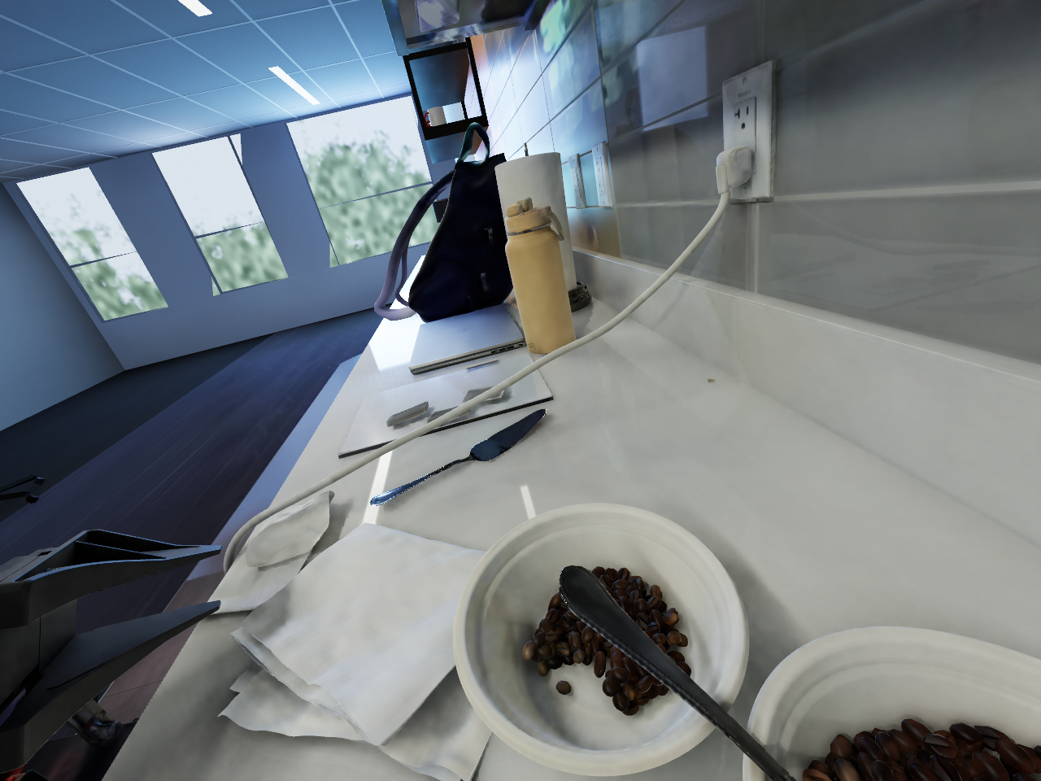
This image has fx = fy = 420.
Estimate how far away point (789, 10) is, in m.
0.35
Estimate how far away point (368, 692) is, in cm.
23.1
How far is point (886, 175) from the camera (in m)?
0.30
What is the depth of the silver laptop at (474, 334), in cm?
89.5
